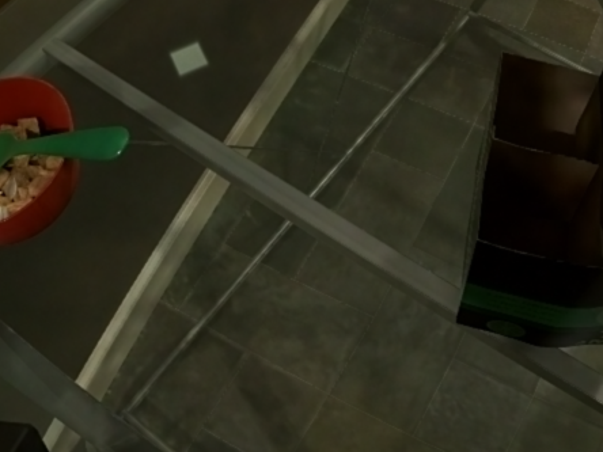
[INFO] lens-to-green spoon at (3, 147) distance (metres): 0.443
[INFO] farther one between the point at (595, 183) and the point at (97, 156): point at (97, 156)
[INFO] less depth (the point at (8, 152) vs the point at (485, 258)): point at (485, 258)
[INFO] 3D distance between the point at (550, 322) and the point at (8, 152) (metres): 0.359
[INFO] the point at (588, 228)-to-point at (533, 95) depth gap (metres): 0.051
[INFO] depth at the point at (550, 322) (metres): 0.330
